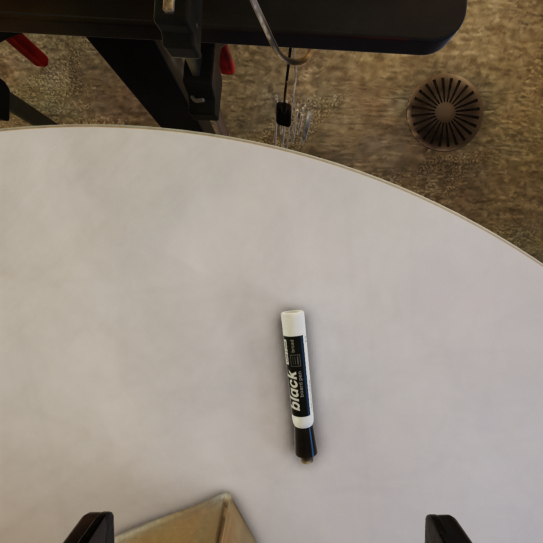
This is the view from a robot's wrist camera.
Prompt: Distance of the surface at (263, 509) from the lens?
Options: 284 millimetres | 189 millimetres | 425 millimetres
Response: 284 millimetres

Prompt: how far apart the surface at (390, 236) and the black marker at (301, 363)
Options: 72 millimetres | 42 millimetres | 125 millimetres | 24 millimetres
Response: 125 millimetres

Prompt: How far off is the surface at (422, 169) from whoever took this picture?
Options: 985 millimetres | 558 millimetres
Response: 985 millimetres

